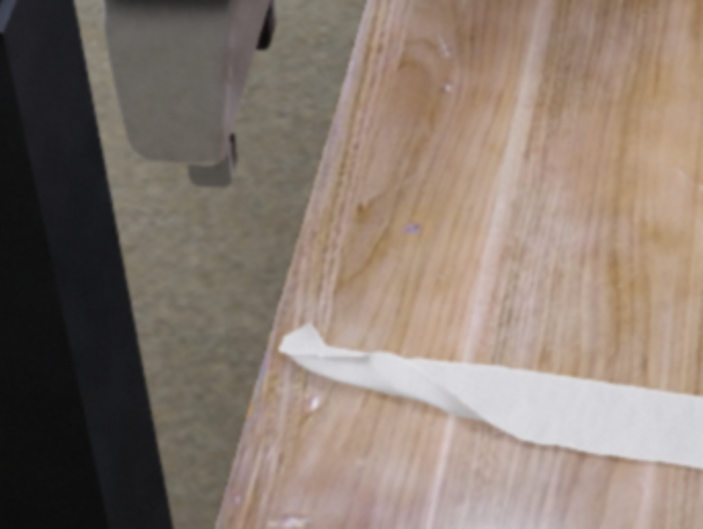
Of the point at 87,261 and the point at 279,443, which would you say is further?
the point at 87,261

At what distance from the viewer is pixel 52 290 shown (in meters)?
1.826

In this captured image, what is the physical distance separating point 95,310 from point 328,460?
0.585 m

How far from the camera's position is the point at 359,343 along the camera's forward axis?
56.44 inches

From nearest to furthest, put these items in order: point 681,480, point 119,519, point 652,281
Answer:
point 681,480 → point 652,281 → point 119,519

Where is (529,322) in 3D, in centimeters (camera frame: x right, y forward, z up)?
(9.9, 143.5, -3.2)

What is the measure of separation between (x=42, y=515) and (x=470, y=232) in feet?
2.067

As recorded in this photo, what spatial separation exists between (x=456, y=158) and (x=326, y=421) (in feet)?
0.731

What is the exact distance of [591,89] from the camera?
157.9cm

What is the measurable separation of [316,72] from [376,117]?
1443mm

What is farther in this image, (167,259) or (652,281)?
(167,259)

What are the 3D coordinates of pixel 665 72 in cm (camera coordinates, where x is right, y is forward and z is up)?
(19.1, 158.5, 11.7)

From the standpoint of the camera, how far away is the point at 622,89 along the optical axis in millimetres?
1577

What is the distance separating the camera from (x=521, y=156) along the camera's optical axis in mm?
1538

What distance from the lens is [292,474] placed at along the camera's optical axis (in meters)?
1.365

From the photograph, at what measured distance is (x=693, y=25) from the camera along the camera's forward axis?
161.7 centimetres

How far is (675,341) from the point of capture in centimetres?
141.6

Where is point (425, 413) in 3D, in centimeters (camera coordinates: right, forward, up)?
(4.0, 139.1, -8.0)

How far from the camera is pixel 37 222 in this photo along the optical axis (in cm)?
178.2

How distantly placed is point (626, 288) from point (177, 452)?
1.194m

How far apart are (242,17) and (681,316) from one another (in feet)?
1.550

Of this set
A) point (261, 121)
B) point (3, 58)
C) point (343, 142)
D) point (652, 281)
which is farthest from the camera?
point (261, 121)

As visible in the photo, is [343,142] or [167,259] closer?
[343,142]
